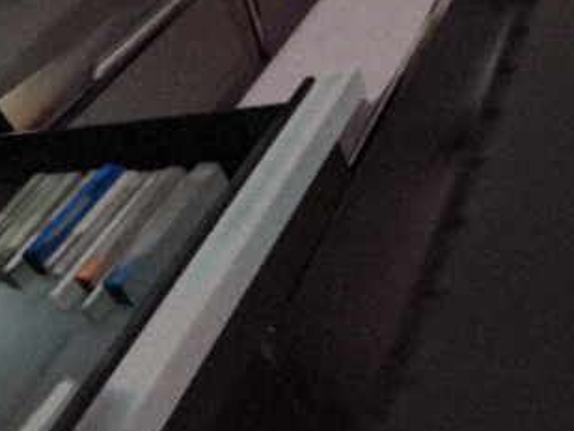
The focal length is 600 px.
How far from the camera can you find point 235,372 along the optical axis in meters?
0.28

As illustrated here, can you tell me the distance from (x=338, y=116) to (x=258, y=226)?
0.08 metres

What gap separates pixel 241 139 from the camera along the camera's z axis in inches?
14.42

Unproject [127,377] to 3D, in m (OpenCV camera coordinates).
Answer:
(-0.055, 0.056, 0.202)

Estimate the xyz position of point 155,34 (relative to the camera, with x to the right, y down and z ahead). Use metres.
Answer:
(-0.214, -0.292, 0.946)

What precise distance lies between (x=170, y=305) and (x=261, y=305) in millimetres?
74

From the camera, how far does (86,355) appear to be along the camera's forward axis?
316 mm

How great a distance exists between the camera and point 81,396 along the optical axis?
0.20 meters

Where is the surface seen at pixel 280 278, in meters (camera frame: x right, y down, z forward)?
(-0.005, 0.031, 0.304)

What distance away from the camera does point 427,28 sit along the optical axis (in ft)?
3.61

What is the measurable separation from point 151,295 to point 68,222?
0.20 m

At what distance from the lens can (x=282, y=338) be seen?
0.80m

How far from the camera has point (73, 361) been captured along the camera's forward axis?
316 mm

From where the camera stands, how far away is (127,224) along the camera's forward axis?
37.4 cm

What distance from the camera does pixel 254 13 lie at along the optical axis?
1189 millimetres
